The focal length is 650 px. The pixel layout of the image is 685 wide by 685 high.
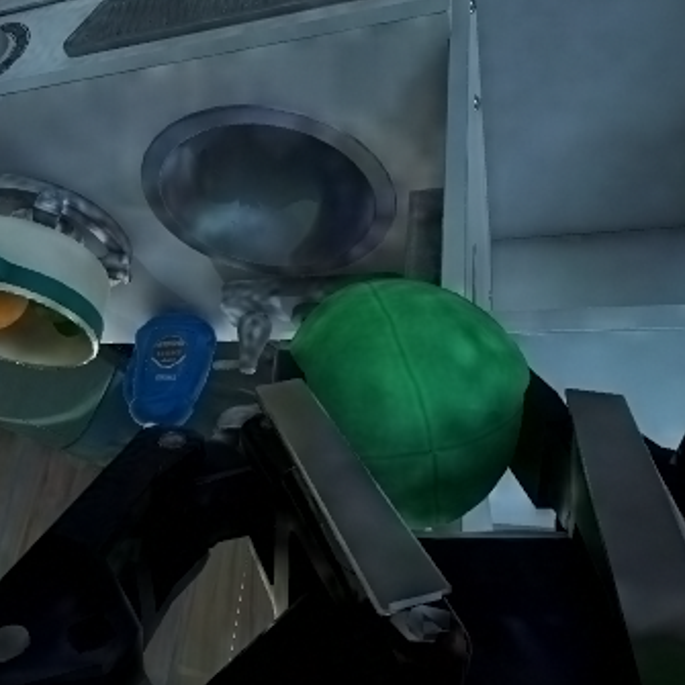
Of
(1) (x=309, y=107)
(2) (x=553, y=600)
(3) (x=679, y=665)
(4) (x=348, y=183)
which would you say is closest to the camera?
(3) (x=679, y=665)

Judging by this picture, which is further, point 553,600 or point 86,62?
point 86,62

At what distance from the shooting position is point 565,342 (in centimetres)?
23.3

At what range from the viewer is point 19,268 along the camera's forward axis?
391 millimetres

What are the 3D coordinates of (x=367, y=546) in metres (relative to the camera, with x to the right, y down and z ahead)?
(0.003, 0.025, 0.081)

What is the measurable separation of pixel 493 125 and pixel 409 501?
1.244 feet

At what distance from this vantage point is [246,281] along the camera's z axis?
509 millimetres

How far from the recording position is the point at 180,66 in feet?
1.09

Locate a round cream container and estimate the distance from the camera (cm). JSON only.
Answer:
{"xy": [5, 250], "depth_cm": 39.5}

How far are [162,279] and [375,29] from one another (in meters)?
0.28

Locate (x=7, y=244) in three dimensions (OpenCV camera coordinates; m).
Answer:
(-0.215, -0.063, 0.397)

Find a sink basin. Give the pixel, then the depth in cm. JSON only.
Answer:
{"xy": [197, 189], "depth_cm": 46.1}

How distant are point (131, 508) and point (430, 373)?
0.07 m

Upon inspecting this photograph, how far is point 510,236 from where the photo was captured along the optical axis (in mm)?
571

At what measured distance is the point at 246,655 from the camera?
0.257 ft

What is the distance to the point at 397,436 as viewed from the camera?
139mm

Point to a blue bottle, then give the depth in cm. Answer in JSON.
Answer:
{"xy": [170, 360], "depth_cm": 54.4}

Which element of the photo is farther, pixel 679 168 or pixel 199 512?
pixel 679 168

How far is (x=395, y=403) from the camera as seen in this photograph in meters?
0.14

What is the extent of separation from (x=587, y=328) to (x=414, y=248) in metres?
0.09
